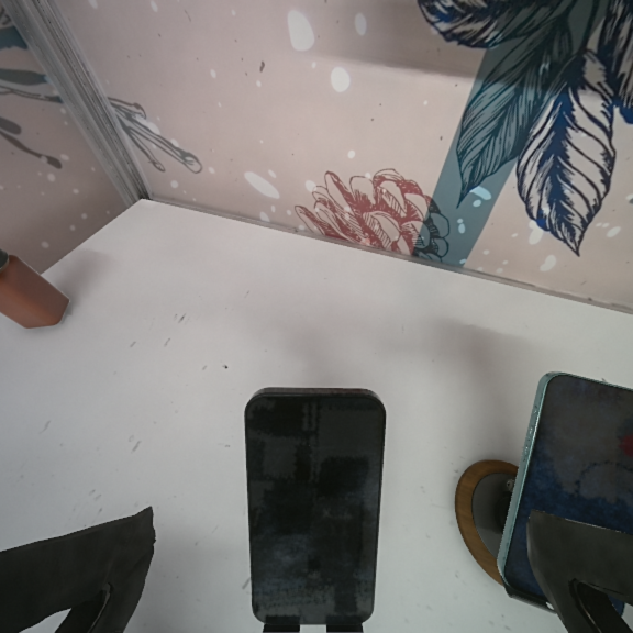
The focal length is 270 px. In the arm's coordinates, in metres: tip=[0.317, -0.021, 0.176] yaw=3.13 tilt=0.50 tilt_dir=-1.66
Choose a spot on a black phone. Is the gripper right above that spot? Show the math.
Black phone: pixel (330, 441)
Spot straight below the gripper: (327, 522)
Offset right in the image ~ 0.001 m
Offset up in the image ~ 0.034 m
Image right, in the arm's axes = (cos(yaw), sin(yaw)) = (cos(3.13), sin(3.13)) = (-1.000, 0.012)
Image up, in the arm's axes = (-sin(yaw), cos(yaw)) = (-0.012, -1.000)
Move = offset right * image right + offset up * image up = 0.001 * (-1.000, 0.012) + 0.034 * (-0.012, -1.000) = (-0.001, -0.034) m
Goal = tip + move = (0.317, -0.021) + (-0.001, -0.034) = (0.316, -0.055) m
Length of the move = sqrt((-0.001)**2 + (-0.034)**2) = 0.034 m
Lined up (within 0.02 m)? 0.034 >= 0.02, so no
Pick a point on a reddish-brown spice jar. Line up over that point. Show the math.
Reddish-brown spice jar: pixel (41, 297)
Spot straight below the gripper: (327, 522)
Offset right in the image ~ -0.335 m
Offset up in the image ~ 0.210 m
Image right, in the arm's axes = (cos(yaw), sin(yaw)) = (cos(3.13), sin(3.13)) = (-1.000, 0.012)
Image up, in the arm's axes = (-sin(yaw), cos(yaw)) = (-0.012, -1.000)
Move = offset right * image right + offset up * image up = -0.335 * (-1.000, 0.012) + 0.210 * (-0.012, -1.000) = (0.332, -0.214) m
Goal = tip + move = (0.317, -0.021) + (0.332, -0.214) = (0.649, -0.235) m
Length of the move = sqrt(0.332**2 + (-0.214)**2) = 0.395 m
Lined up to begin with (within 0.02 m)? 0.395 >= 0.02, so no
